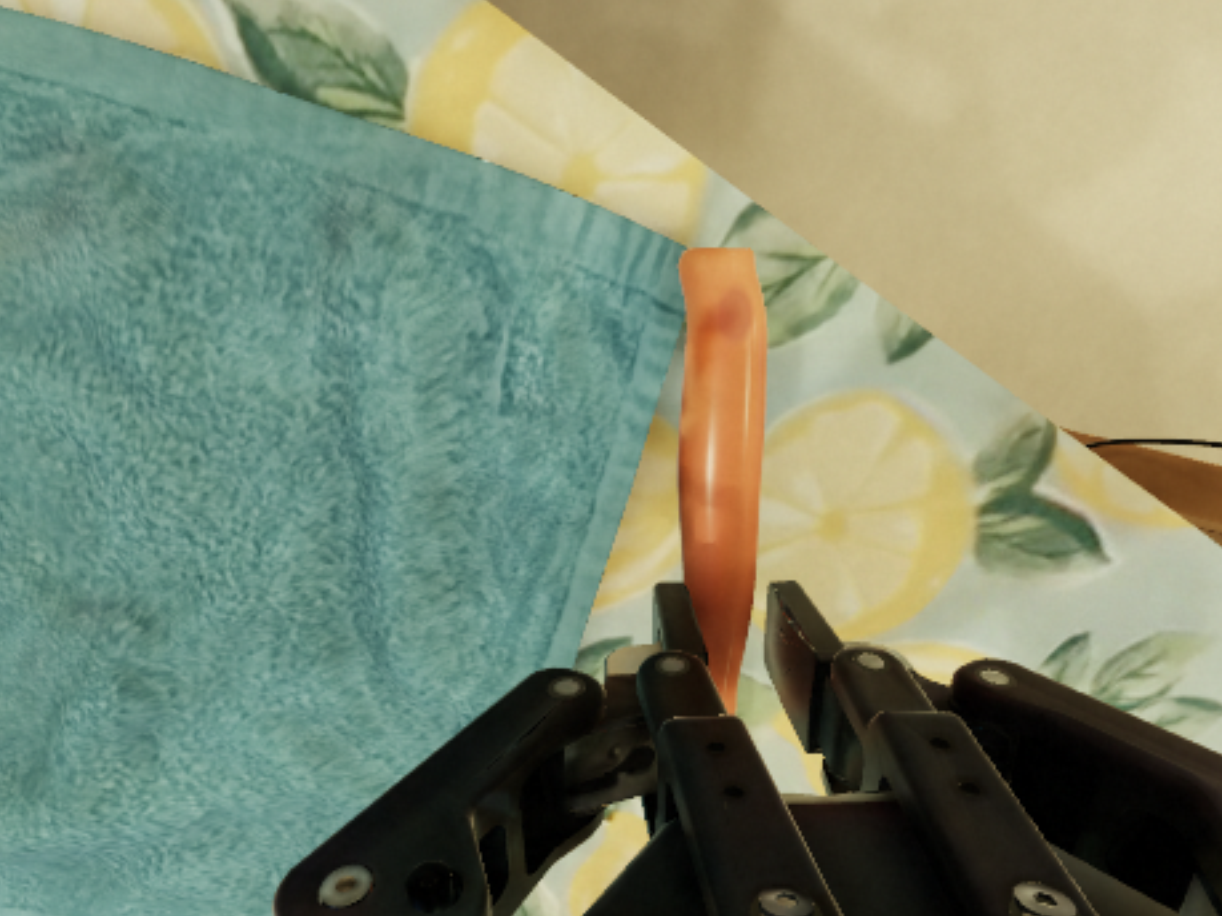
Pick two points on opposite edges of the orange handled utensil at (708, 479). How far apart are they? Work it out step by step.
True size ≈ 1.7 cm
Opposite edges: (676, 479), (761, 480)
Size in the image = √((761 - 676)² + (480 - 479)²) = 85 px
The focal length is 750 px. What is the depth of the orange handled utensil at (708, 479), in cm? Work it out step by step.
Depth = focal length × true size / size in the image = 750 × 1.7 / 85 = 15.0 cm
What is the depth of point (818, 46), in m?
0.824
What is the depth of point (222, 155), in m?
0.179
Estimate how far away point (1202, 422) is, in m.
0.990
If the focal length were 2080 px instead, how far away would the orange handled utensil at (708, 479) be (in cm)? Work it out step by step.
Depth = focal length × true size / size in the image = 2080 × 1.7 / 85 = 41.6 cm
